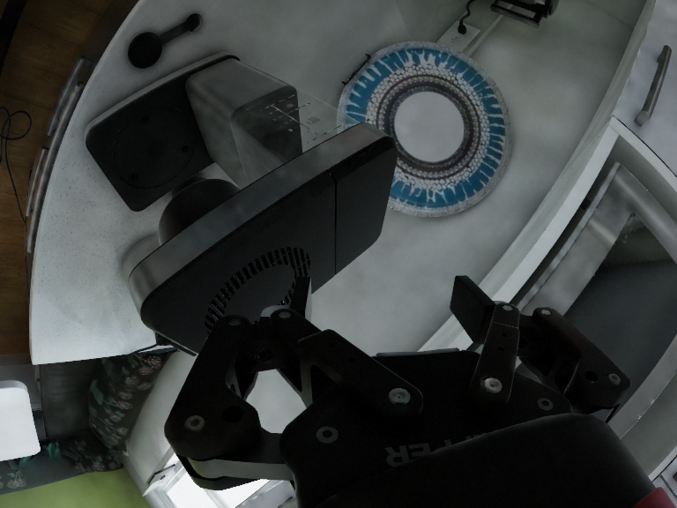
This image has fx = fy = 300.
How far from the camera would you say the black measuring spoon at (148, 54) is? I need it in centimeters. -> 28.3 cm.
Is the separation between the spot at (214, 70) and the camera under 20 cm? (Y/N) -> N.
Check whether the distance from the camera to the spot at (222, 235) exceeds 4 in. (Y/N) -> Y.
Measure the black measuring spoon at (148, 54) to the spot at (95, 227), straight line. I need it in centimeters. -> 30.0 cm.
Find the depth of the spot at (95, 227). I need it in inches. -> 15.5 in.
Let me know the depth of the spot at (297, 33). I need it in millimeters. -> 427 mm.
